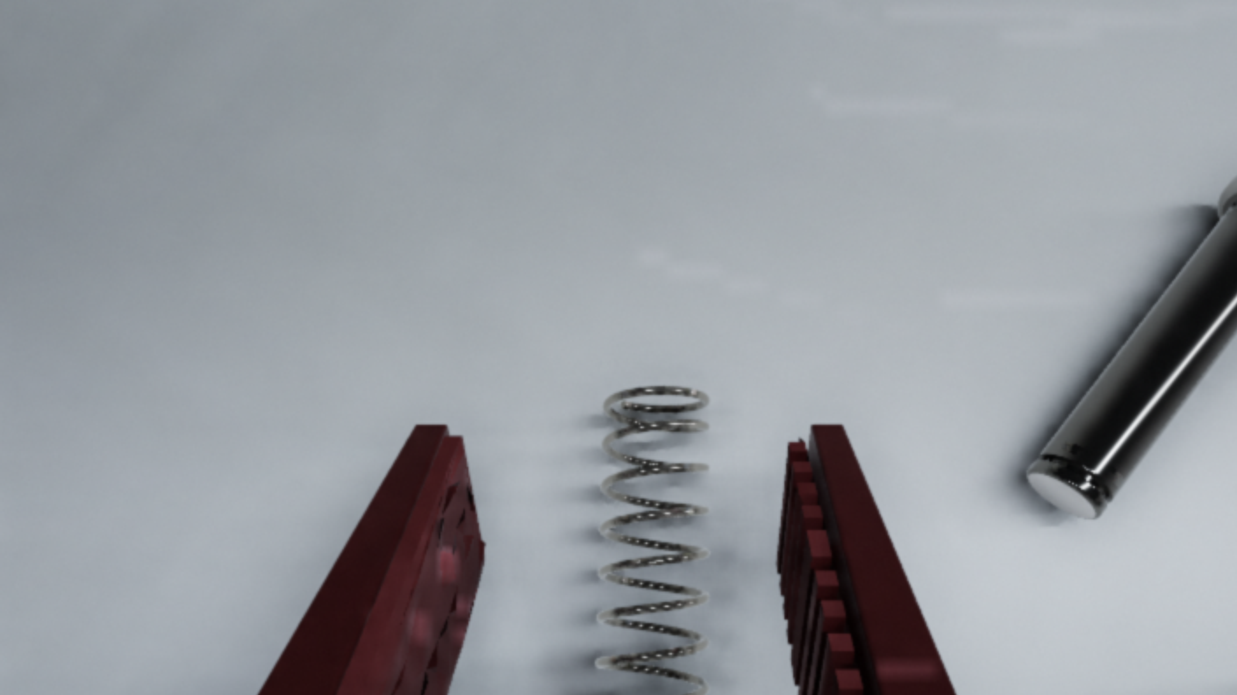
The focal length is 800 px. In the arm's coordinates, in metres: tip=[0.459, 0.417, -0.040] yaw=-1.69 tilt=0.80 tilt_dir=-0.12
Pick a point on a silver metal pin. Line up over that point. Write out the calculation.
Silver metal pin: at (1148, 401)
Where the gripper would land: (639, 515)
Error right in the picture ≈ 0.074 m
Error up in the picture ≈ 0.015 m
Picture right, in the arm's axes = (cos(yaw), sin(yaw)) = (cos(-1.69), sin(-1.69)) = (-0.119, -0.993)
Picture up, in the arm's axes = (-sin(yaw), cos(yaw)) = (0.993, -0.119)
Move = error right × picture right + error up × picture up = 0.074 × (-0.119, -0.993) + 0.015 × (0.993, -0.119) = (0.006, -0.075) m
New position = tip + move = (0.459, 0.417) + (0.006, -0.075) = (0.465, 0.342) m
Distance to move = √(0.006² + (-0.075)²) = 0.075 m
Already lined up (within 0.02 m)? 0.075 ≥ 0.02, so no
